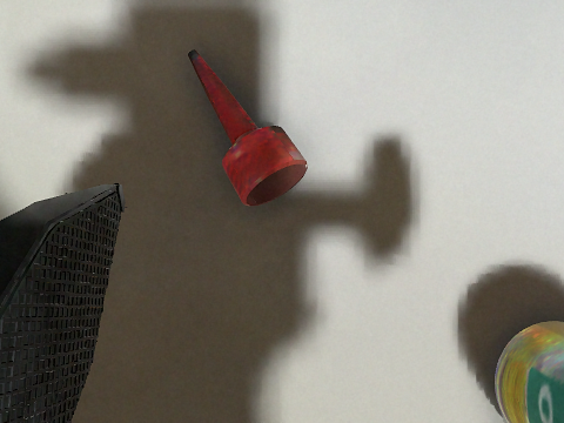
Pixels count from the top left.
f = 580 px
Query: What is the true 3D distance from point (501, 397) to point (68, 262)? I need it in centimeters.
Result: 17.6 cm
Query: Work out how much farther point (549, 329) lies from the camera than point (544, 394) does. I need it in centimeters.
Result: 2.8 cm
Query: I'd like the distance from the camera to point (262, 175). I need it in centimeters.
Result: 19.0 cm
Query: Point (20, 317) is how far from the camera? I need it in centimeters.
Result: 6.6 cm
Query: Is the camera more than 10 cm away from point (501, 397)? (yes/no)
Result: Yes
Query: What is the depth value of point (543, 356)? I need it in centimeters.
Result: 18.8 cm
